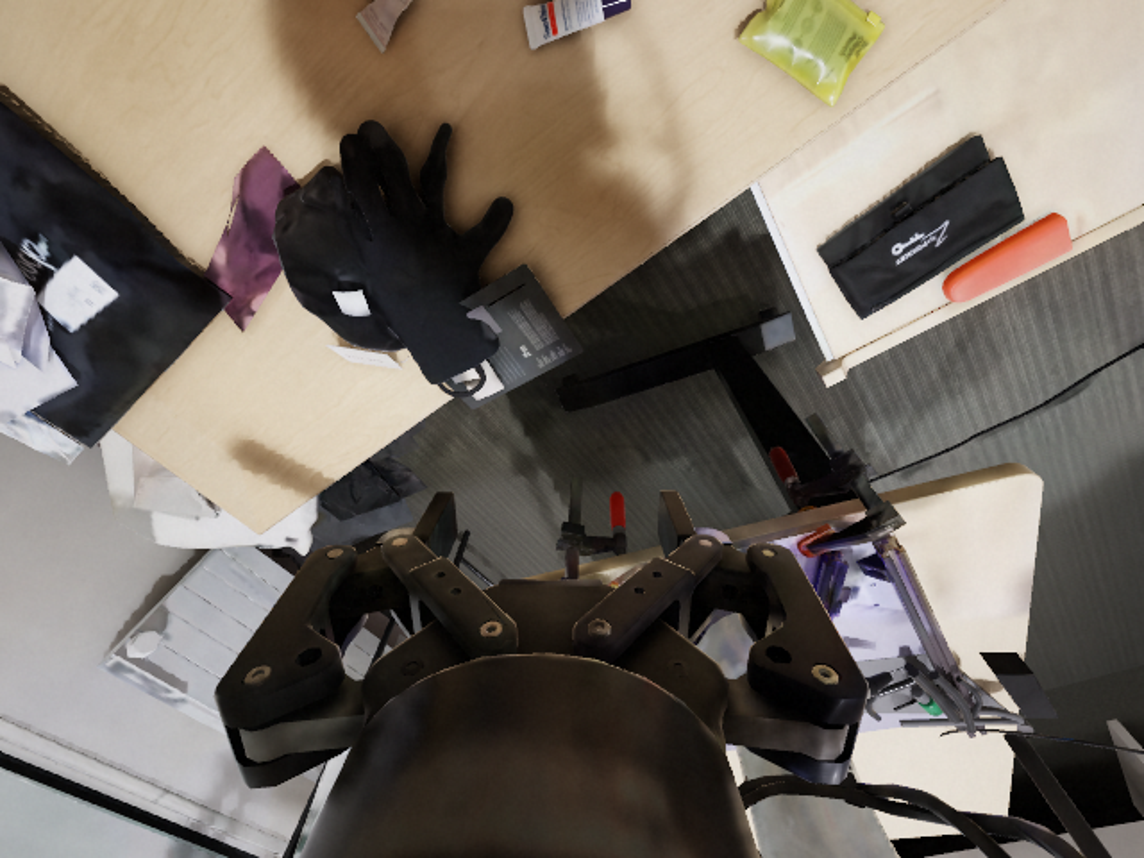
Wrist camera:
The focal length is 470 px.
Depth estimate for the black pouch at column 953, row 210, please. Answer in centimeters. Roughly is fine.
48 centimeters, roughly.

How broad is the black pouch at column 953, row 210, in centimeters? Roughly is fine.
Looks like 10 centimeters.

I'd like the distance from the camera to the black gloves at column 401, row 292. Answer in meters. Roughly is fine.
Around 0.45 meters.

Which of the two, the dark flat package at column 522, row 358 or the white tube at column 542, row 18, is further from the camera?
the dark flat package

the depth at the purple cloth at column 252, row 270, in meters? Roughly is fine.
Roughly 0.49 meters from the viewpoint.

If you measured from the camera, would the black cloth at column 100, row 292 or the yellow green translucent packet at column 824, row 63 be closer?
The nearer one is the yellow green translucent packet.

